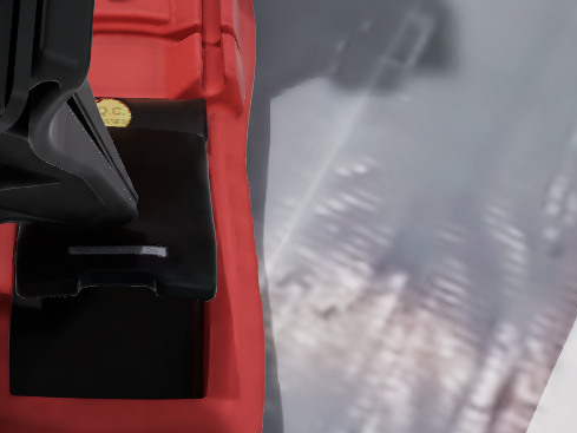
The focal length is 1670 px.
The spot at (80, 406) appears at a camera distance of 0.405 m.
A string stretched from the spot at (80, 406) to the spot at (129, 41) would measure 0.115 m.
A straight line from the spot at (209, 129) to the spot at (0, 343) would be 0.089 m long.
